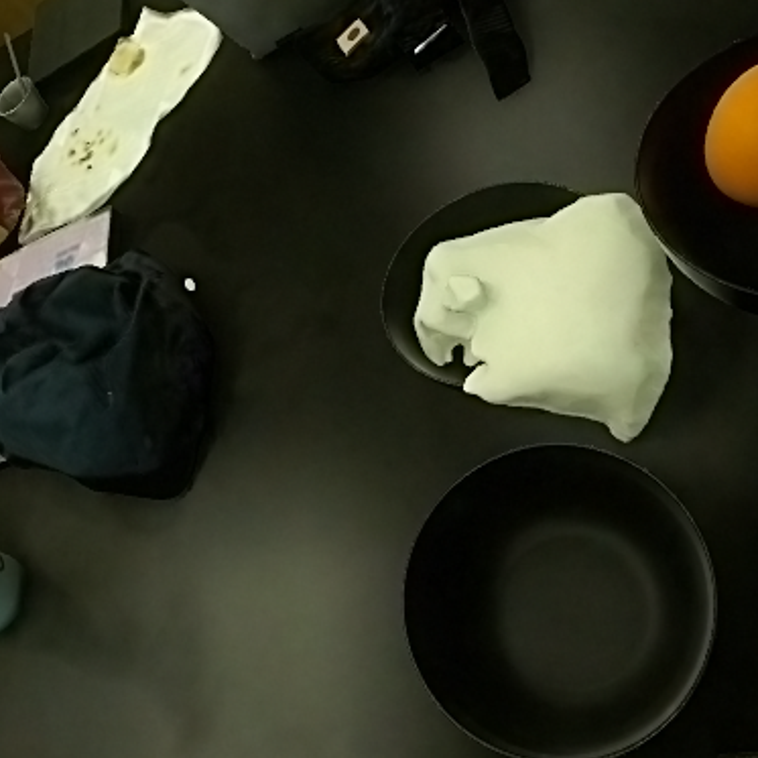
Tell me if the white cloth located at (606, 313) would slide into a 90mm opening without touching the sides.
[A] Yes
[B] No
[B]
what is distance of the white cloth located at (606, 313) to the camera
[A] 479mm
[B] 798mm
[A]
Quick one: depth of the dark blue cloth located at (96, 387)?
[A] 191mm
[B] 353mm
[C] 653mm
[C]
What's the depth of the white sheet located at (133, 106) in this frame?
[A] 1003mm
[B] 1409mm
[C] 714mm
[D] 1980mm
[A]
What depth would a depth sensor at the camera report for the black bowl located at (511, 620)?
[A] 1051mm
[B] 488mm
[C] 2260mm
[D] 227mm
[B]
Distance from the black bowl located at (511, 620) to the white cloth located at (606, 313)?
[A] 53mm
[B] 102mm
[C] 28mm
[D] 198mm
[D]
